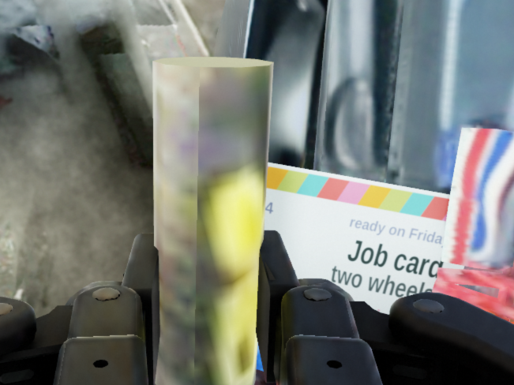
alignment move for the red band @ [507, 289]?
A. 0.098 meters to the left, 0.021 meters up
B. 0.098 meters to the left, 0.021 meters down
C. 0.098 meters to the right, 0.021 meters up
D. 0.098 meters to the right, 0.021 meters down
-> D. 0.098 meters to the right, 0.021 meters down
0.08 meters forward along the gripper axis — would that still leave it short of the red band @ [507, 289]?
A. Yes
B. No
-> B. No
